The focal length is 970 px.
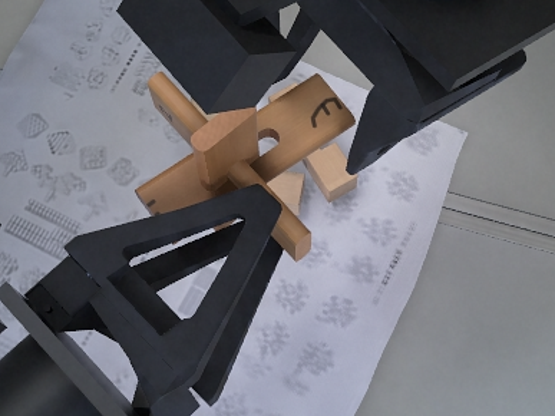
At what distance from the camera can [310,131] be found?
401 mm

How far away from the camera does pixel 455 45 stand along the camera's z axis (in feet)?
0.989

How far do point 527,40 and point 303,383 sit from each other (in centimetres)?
27.7

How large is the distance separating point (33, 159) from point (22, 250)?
0.057 meters

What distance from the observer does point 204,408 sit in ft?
1.752

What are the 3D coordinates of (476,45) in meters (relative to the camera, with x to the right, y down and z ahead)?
(0.062, -0.051, 0.304)

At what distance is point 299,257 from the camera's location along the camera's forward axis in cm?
39.4

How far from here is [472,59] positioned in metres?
0.300

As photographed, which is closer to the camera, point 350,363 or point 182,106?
point 182,106

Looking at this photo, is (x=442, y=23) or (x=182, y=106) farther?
(x=182, y=106)

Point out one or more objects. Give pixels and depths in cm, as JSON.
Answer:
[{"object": "slotted wood stick", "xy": [221, 141], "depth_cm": 35.4}]

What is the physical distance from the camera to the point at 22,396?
341mm

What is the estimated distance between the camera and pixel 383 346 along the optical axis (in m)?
0.542

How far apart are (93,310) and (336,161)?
236 millimetres

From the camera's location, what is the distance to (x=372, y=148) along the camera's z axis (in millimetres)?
353

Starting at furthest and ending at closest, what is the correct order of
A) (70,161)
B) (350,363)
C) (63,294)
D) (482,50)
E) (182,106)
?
(70,161), (350,363), (182,106), (63,294), (482,50)

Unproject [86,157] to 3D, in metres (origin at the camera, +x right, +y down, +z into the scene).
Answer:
(-0.115, -0.031, 0.586)

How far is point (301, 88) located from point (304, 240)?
0.070 metres
